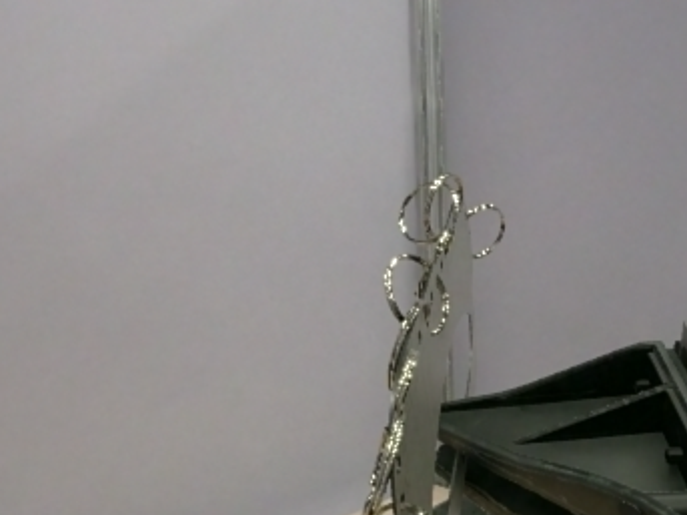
Q1. Find the distance between point 235,335 and the camera.
A1. approx. 73.6 cm

Q2. Looking at this photo, is point 617,119 farther from the camera than the grey metal plate seen at 435,305?
A2. yep

Q3. Work out how far point 611,57 is from the camera's viewpoint.
A3. approx. 75.1 cm

Q4. Estimate depth: point 653,419.
A4. approx. 18.7 cm

Q5. the depth at point 649,273?
A5. approx. 71.4 cm

